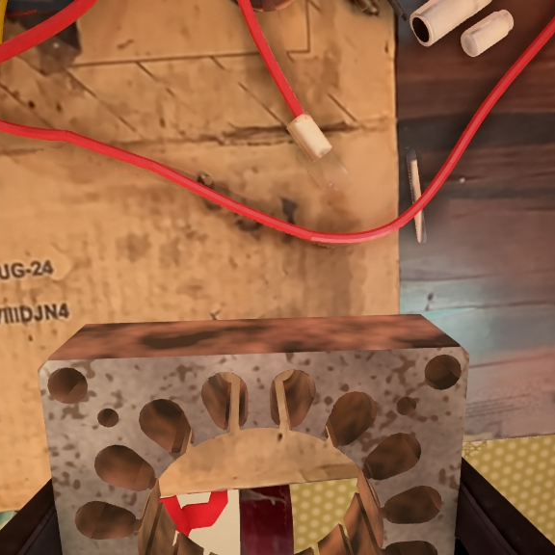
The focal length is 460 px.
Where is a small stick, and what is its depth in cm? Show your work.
Position in the image: (410, 162)
Opposite edges: (410, 149), (416, 200)
Size in pixels = √((416 - 410)² + (200 - 149)²) = 51 px
Physical size ≈ 2.2 cm
Depth = focal length × physical size / size in pixels = 460 × 2.2 / 51 = 19.8 cm
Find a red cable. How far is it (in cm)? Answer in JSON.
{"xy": [541, 39], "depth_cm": 18.9}
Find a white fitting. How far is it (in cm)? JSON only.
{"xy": [488, 34], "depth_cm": 18.2}
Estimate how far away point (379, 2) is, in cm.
18.5
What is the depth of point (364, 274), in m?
0.207
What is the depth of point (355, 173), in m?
0.198
